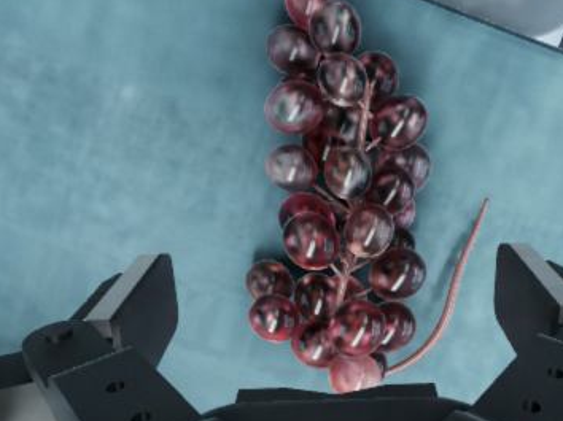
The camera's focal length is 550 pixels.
Question: In terms of distance to the camera, which is greater: the dark red grapes seen at (310, 92) or the surface at (116, 145)?
Answer: the surface at (116, 145)

Question: depth from camera for the surface at (97, 96)
A rough figure will do.
Answer: approximately 23 centimeters

Question: The surface at (342, 409) and the surface at (240, 328): which of them is farther from the lens?
Answer: the surface at (240, 328)

